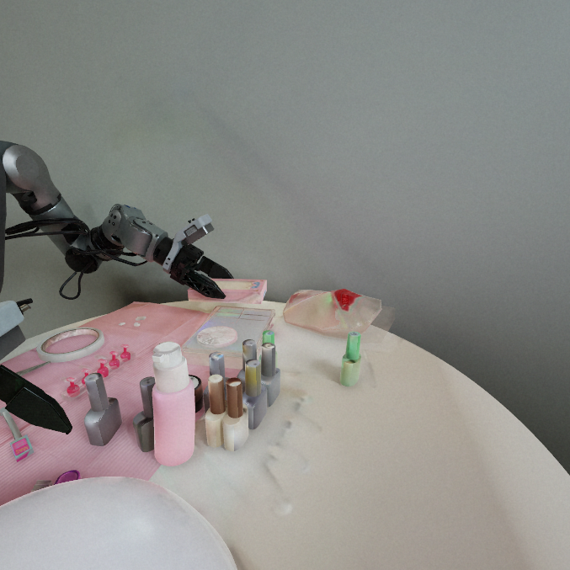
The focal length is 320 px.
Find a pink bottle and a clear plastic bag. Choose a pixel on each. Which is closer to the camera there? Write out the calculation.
Pink bottle: at (178, 418), depth ≈ 26.8 cm
Clear plastic bag: at (321, 311), depth ≈ 51.7 cm
Comparison: 26.8 < 51.7
Closer: pink bottle
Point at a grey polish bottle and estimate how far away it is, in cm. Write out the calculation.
Pixel: (97, 435)
Edges: (85, 427), (122, 417)
Span in pixels = √((122 - 85)² + (427 - 417)²) = 38 px
Physical span ≈ 4.0 cm
Distance from the camera = focal length × physical span / span in pixels = 320 × 4.0 / 38 = 33.7 cm
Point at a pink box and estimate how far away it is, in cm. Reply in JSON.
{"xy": [234, 294], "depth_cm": 51.9}
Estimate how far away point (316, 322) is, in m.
0.514
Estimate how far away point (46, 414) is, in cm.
26.6
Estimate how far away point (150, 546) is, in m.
0.140
